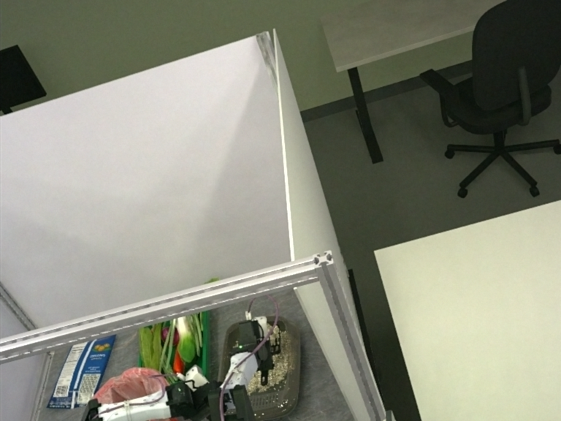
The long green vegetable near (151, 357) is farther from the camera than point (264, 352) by 33cm.
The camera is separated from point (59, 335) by 106cm.
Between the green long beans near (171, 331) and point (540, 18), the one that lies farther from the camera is point (540, 18).
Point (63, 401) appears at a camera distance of 230cm.
